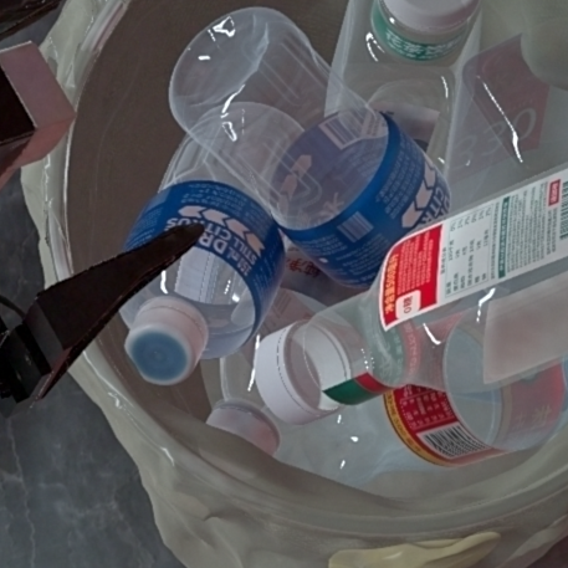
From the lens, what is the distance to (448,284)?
5.094 feet

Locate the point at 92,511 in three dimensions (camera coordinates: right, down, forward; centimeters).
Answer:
(-8.6, 10.2, 180.3)

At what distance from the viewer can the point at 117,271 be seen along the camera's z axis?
1356 mm

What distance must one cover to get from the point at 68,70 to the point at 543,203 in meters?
0.189

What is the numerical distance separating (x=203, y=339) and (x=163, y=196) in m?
0.075

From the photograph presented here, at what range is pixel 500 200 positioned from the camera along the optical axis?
5.090 feet

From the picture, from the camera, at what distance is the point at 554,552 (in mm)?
1793

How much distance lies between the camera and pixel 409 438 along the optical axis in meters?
1.672

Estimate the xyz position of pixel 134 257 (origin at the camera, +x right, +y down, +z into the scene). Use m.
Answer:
(-0.050, -0.009, 1.362)

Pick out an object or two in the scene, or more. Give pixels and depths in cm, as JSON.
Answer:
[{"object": "clear plastic bottle", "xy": [341, 169], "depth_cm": 162.2}]

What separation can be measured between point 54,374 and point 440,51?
12.51 inches

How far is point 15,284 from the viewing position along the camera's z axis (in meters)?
1.825

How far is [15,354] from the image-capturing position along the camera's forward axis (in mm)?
1364

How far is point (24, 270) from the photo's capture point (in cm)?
182.7
